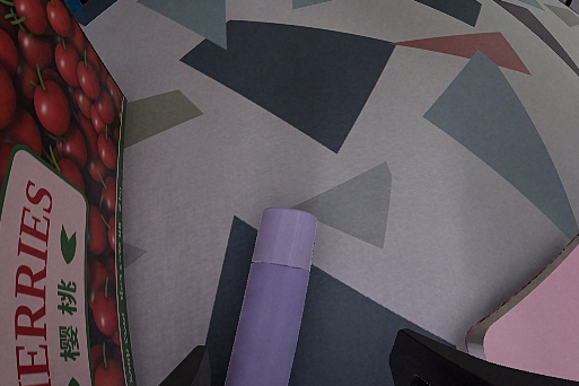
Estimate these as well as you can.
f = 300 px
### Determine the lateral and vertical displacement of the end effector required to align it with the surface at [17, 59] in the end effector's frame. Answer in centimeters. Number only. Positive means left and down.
(10.2, -9.2)

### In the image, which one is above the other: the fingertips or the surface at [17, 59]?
the surface at [17, 59]

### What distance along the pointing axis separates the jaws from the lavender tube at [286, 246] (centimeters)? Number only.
2.8

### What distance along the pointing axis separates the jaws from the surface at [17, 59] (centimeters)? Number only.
2.7

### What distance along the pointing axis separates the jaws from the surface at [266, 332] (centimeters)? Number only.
1.1

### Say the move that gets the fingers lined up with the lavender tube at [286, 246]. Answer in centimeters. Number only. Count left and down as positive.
(0.4, -2.4)

